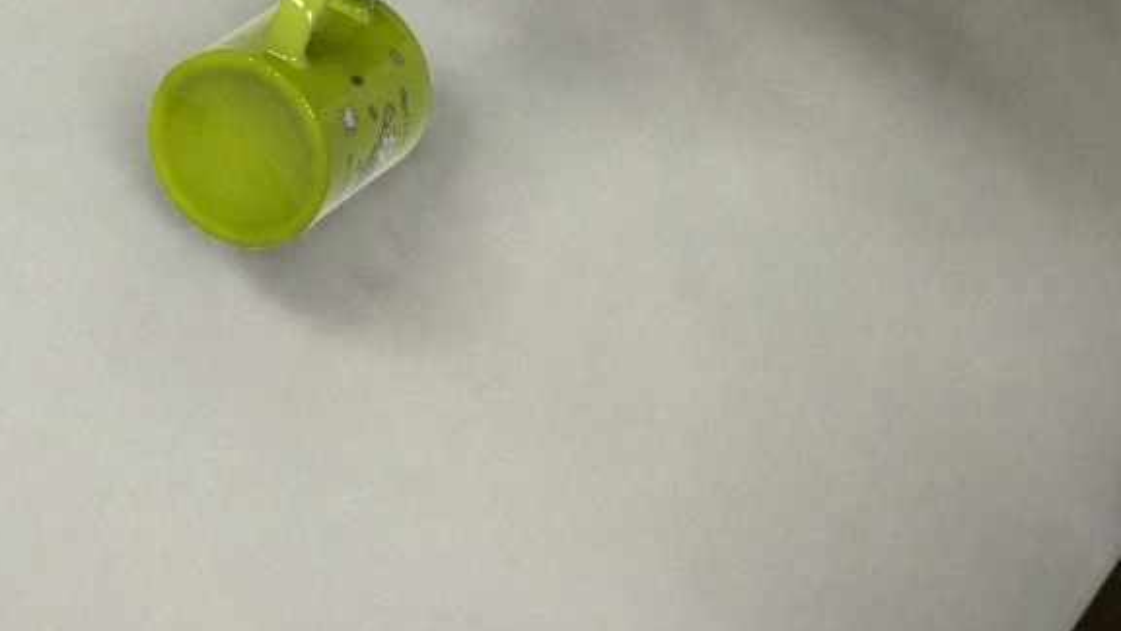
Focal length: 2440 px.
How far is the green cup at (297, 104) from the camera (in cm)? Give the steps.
Actual size: about 12.4 cm
Edge pixels: (174, 204), (402, 21)
Size in pixels = sqrt((402 - 174)^2 + (204 - 21)^2) = 292 px
Distance = focal length * actual size / size in pixels = 2440 * 12.4 / 292 = 103.6 cm
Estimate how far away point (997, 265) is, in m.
1.07
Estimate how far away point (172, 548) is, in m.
1.01
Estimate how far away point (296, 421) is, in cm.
103.1
